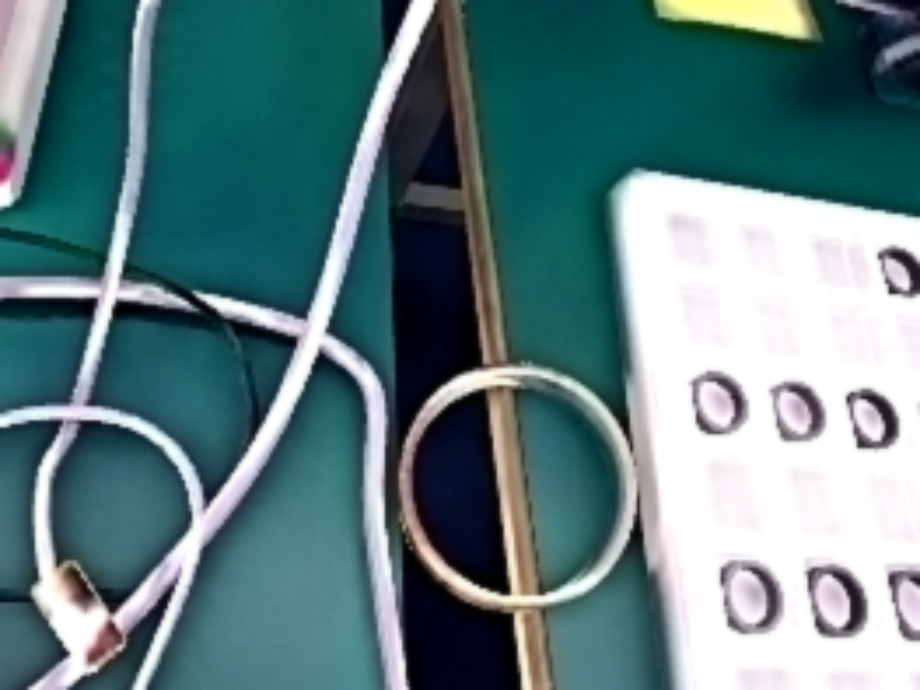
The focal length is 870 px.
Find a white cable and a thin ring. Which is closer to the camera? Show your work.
White cable: at (92, 411), depth ≈ 26.6 cm
Thin ring: at (617, 457), depth ≈ 31.8 cm
Comparison: 26.6 < 31.8
Closer: white cable
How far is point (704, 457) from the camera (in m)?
0.329
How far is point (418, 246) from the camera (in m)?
1.196
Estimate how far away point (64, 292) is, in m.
0.283
